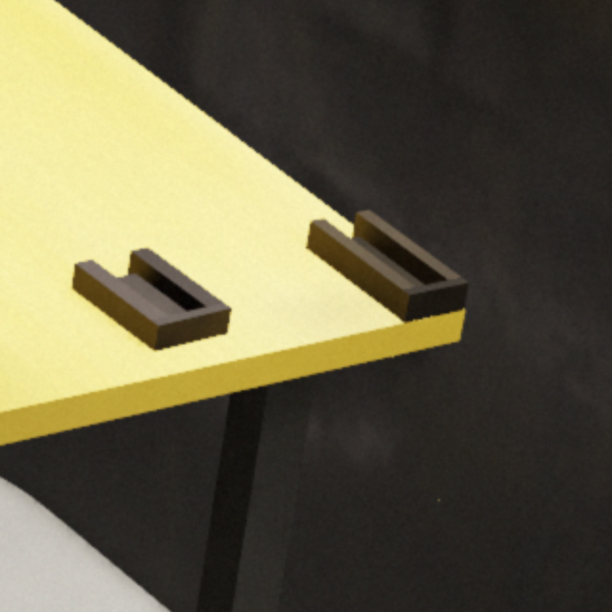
Input: As seen in the photo, which lies farther from the camera: the surface at (438,73) or the dark bracket seen at (184,318)?
Output: The surface at (438,73)
Input: What's the depth of the surface at (327,408) in this frame?
Output: 3.03 metres
Input: Is the surface at (196,570) less than 1.6 metres away from where the picture was taken?
Output: No
Input: How far is the surface at (155,23) from where the picture was taken?
Output: 3.10 metres
Input: What's the distance between the surface at (438,73) and the dark bracket seen at (184,318)?
Output: 0.75 metres
Input: Please report the distance between the lens and the surface at (480,106).
Output: 2.82 metres
Input: From this vantage point, how far off is the surface at (567,482)?
Output: 2.79 metres
Input: how far apart the surface at (327,408) and the surface at (155,23)
Output: 0.39 metres
